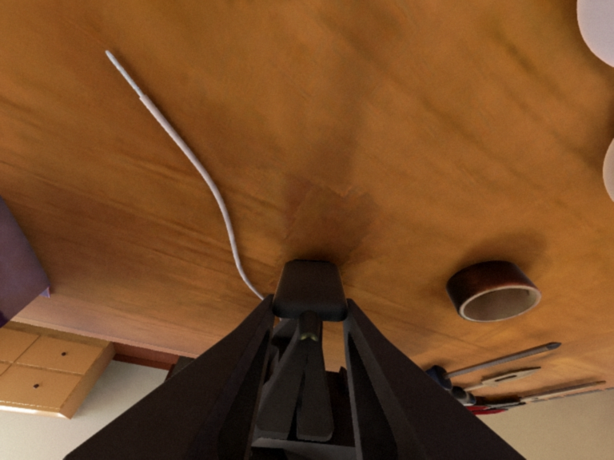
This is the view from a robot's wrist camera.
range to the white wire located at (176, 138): 8.6 cm.
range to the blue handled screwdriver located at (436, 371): 22.8 cm.
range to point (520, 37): 6.4 cm.
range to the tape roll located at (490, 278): 11.9 cm.
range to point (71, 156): 9.7 cm.
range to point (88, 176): 10.4 cm.
